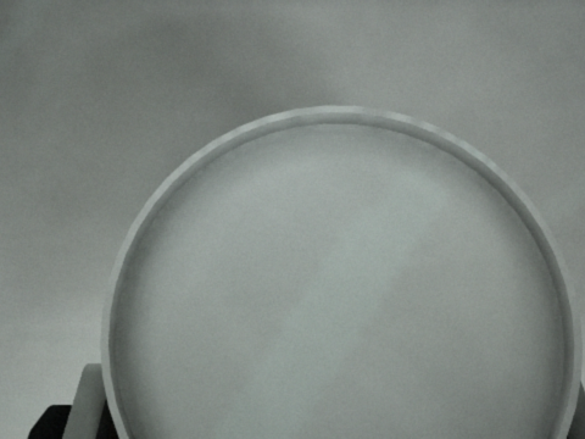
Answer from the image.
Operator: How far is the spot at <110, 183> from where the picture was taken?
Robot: approx. 218 millimeters
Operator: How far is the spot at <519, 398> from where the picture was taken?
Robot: approx. 102 millimeters
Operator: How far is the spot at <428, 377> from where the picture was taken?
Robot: approx. 103 millimeters
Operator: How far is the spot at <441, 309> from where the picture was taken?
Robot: approx. 105 millimeters
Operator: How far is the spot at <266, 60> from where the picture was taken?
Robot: approx. 187 millimeters
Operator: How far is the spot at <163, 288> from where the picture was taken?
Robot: approx. 106 millimeters
